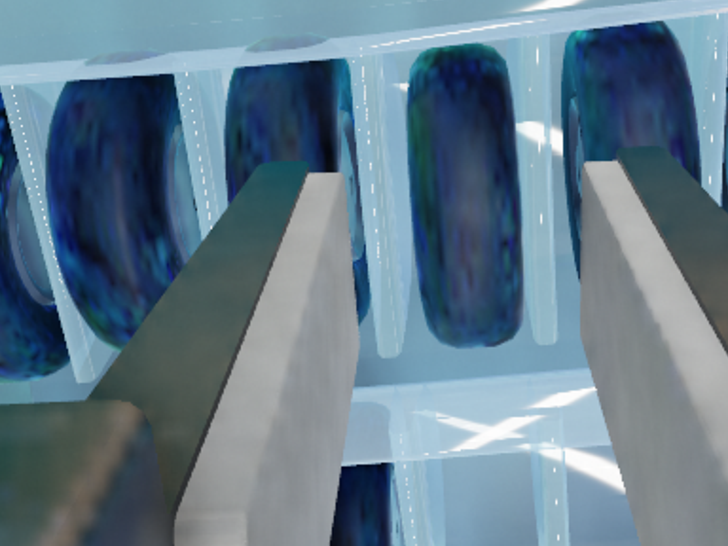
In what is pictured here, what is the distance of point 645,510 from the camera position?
6.1cm

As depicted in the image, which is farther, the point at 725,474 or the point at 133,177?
the point at 133,177

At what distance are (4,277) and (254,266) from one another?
0.081m

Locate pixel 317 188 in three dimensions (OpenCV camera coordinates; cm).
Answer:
(-0.4, -0.7, 8.1)

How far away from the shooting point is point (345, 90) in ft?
0.472

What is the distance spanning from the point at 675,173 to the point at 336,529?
0.299ft

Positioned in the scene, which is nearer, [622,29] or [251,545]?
[251,545]

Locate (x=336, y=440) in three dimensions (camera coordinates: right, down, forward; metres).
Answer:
(-0.002, 0.012, 0.072)

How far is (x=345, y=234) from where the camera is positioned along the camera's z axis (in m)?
0.085

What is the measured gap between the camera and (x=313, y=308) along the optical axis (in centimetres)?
6.4

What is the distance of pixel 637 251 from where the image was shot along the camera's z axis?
2.53 inches

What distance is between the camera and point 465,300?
0.127 metres

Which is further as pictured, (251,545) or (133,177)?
(133,177)

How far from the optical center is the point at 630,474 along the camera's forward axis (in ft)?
0.216

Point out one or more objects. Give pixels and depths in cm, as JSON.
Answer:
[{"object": "wheel", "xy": [457, 213], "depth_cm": 12.2}]

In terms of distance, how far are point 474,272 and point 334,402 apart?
0.055m

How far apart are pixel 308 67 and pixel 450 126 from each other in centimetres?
2.1

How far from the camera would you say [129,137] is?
12.7 cm
